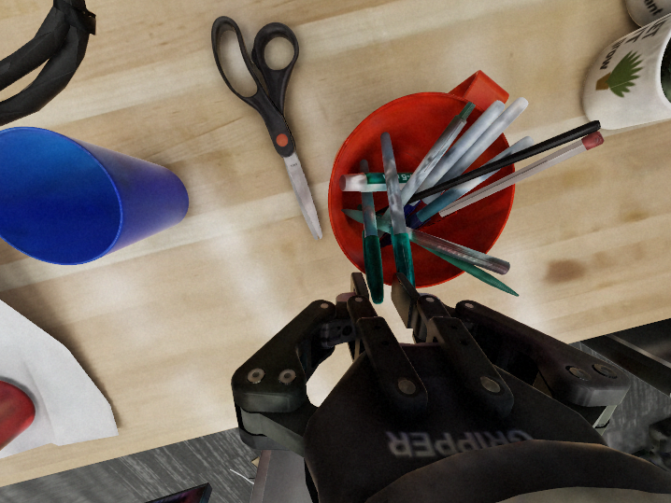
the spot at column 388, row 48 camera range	21 centimetres.
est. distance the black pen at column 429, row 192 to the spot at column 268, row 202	15 centimetres.
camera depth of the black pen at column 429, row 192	19 centimetres.
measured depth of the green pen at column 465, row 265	18 centimetres.
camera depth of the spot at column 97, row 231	19 centimetres.
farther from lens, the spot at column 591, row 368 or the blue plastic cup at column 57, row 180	The blue plastic cup at column 57, row 180.
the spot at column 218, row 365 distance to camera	28 centimetres.
